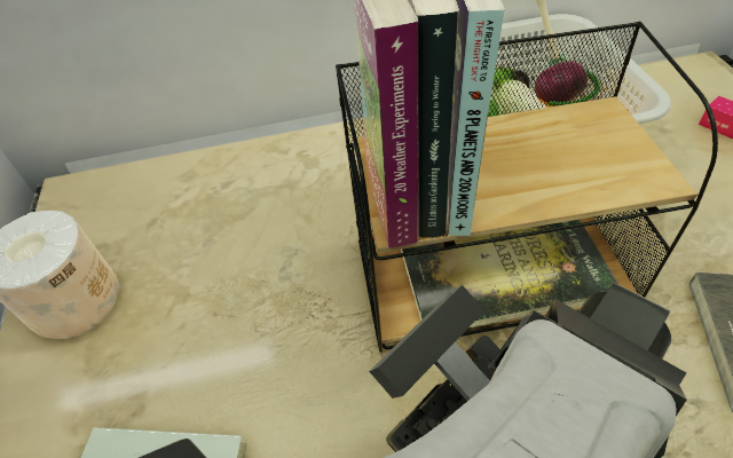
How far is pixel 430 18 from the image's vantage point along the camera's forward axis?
0.967 feet

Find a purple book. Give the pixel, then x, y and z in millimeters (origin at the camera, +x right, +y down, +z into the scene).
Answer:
[383, 56], at (10, -101, 304)

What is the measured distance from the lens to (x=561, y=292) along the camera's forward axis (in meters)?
0.557

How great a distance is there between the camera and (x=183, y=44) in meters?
0.711

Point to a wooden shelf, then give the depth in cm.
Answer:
(590, 176), 47.6 cm

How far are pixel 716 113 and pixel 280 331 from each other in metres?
0.678

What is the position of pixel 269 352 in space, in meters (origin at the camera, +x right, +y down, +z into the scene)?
(-0.107, 0.135, 0.568)

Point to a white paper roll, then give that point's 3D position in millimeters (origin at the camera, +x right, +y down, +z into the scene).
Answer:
(56, 275), at (-319, 48, 532)

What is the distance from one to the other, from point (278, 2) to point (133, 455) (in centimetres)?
57.1

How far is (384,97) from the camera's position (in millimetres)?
325

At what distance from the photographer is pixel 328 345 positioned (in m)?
0.568

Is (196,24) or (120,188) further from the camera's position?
(120,188)

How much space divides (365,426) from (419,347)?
18.9cm

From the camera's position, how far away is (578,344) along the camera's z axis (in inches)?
8.43

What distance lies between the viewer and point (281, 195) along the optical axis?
72.9cm

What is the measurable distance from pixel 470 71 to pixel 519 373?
210 millimetres

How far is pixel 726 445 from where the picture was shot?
1.552 ft

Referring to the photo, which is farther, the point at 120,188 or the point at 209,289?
the point at 120,188

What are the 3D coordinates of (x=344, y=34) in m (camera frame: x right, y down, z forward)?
(-0.033, -0.284, 0.754)

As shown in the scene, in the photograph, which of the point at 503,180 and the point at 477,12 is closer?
the point at 477,12
